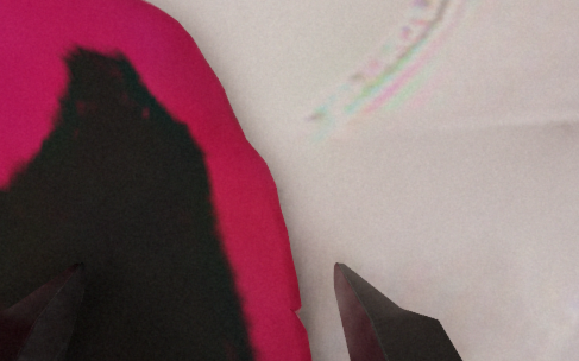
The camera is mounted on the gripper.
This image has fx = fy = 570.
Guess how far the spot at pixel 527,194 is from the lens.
~18.2 centimetres

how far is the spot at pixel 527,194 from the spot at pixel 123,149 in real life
~12.2 centimetres

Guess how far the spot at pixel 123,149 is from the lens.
~16.0 centimetres

